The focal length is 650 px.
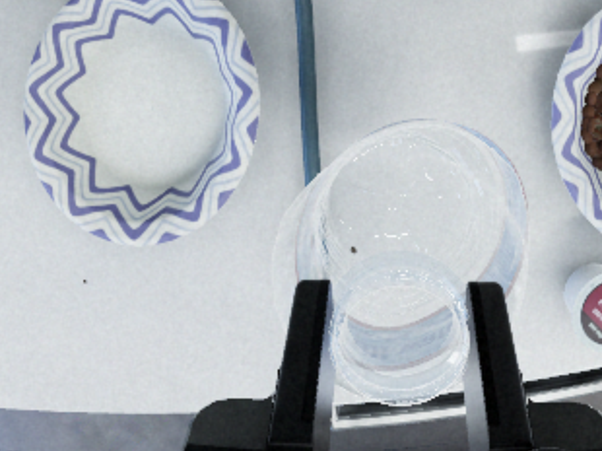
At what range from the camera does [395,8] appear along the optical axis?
358 mm

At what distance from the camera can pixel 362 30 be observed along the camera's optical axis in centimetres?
36.3

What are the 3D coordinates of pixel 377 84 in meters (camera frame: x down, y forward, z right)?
(-0.081, 0.367, 0.044)

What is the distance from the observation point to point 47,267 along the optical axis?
1.375 ft

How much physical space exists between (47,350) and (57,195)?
12.7cm

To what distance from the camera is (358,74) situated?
36.8 centimetres

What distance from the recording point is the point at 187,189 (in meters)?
0.374

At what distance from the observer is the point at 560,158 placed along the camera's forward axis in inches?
12.91

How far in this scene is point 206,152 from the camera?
0.386 m

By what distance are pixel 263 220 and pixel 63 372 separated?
18.5 cm

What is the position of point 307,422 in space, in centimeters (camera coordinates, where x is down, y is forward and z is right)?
(2.8, 9.0, 0.0)

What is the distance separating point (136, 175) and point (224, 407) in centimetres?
31.6

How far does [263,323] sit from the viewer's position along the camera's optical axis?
404 millimetres

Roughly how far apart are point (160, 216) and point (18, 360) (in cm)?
17.8

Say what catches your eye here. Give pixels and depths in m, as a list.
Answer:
- clear plastic water bottle [443,187]: 0.136 m
